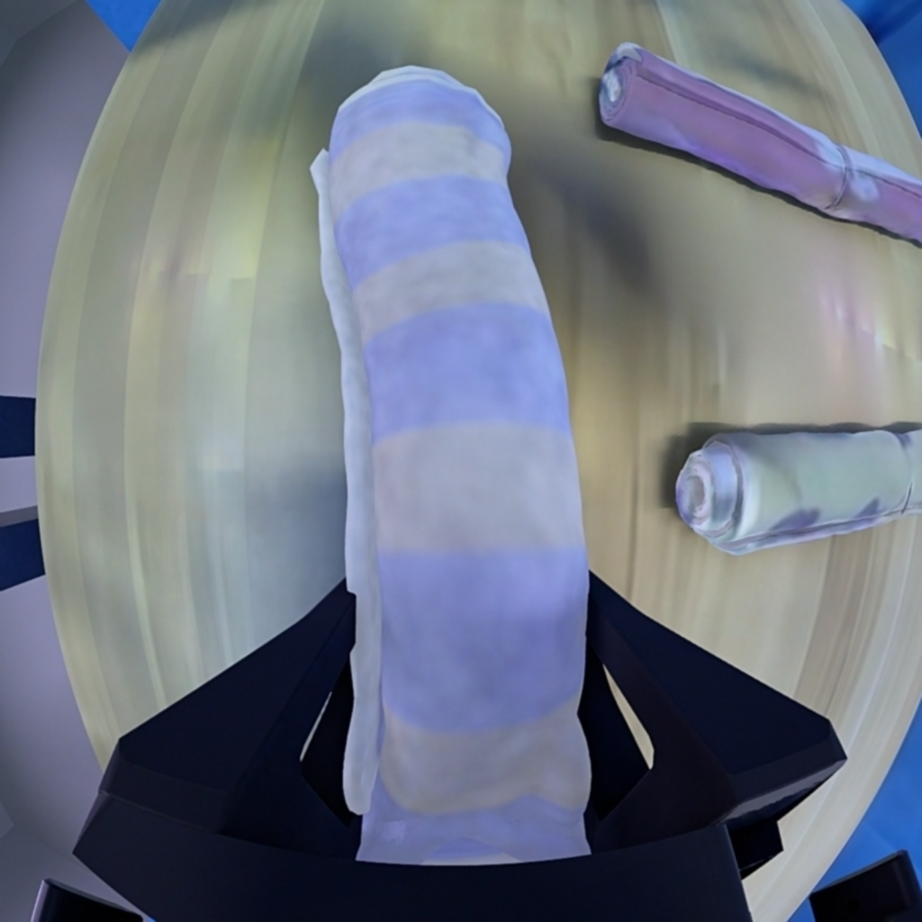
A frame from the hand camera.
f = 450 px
Prompt: you're the gripper. is the green patterned rolled towel located at (718, 489) less than 5 inches from your fingertips? Reply YES or NO.
Response: YES

Prompt: Estimate the left/right move needed to align the gripper with the pink rolled towel located at (627, 94). In inches, please.
Response: Around 2.5 inches to the right.

Prompt: what's the forward distance to the pink rolled towel located at (627, 94) from the fingertips along the approach axis
In inches, please.
Response: 3.8 inches.

Prompt: Along the tool's up/down axis, how far is the pink rolled towel located at (627, 94) from the gripper's pointing line? In inches, please.
Response: I'd say 5.6 inches up.

